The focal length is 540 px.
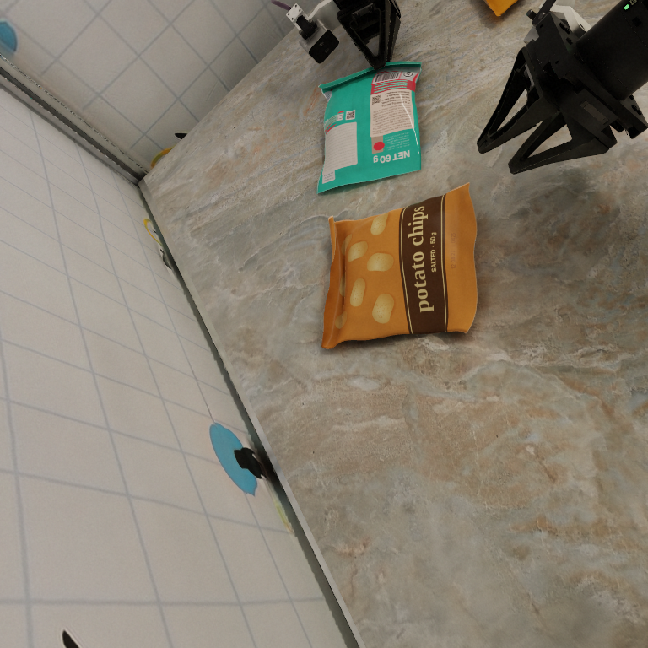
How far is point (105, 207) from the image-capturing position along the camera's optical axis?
0.790 meters

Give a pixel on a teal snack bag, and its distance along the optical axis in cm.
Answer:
[353,113], 67.5 cm

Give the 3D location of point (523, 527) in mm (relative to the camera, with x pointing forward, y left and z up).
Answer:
(425, -156, -160)

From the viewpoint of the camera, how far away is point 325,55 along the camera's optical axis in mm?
745

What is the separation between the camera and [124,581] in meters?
0.337

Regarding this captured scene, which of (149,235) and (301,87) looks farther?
(149,235)

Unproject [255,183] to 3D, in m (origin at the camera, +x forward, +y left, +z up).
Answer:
(0.772, 0.098, 0.200)

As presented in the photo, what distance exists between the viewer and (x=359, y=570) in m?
0.477

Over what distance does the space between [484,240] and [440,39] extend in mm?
318

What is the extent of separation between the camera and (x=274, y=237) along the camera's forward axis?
70.6cm

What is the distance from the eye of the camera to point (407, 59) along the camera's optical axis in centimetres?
71.1

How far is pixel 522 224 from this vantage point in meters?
0.530

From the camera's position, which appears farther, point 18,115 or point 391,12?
point 18,115

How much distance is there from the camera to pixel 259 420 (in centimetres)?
60.0

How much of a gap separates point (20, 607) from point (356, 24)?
690 mm

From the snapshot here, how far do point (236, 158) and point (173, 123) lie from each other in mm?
236

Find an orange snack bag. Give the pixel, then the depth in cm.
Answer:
(430,278), 52.4 cm

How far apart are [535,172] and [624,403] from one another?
0.248 metres

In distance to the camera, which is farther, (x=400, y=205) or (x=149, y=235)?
(x=149, y=235)
